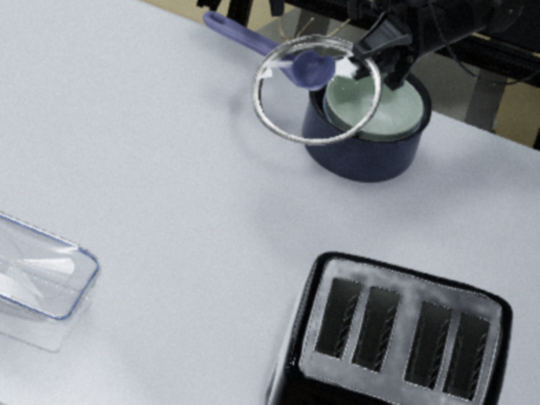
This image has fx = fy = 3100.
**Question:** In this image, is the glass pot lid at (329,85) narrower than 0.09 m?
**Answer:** No.

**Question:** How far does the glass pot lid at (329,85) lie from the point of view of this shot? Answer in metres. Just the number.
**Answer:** 3.93

